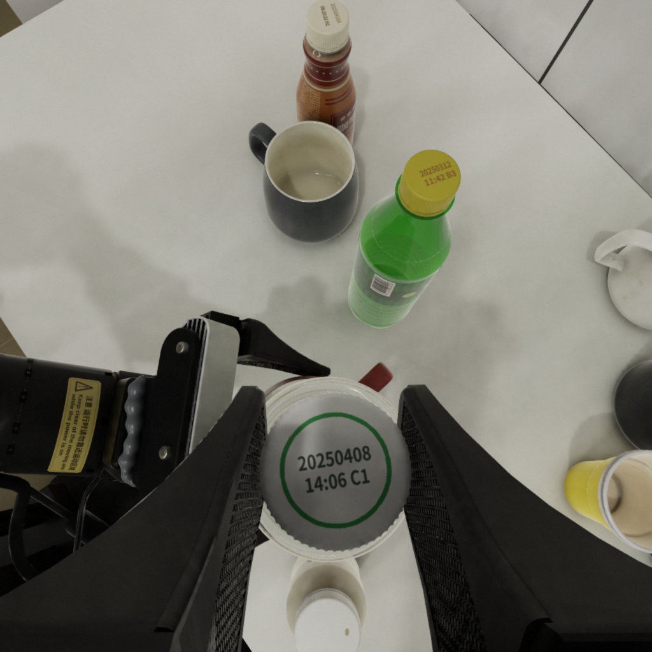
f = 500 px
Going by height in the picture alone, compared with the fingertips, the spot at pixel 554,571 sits lower.
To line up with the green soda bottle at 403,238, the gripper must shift right.
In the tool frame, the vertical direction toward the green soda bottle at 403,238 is down.
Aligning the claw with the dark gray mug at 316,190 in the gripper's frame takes 0.6cm to the left and 3.7cm down.
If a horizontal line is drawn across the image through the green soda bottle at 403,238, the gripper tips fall below it.
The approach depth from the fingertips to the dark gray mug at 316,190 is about 42.4cm.
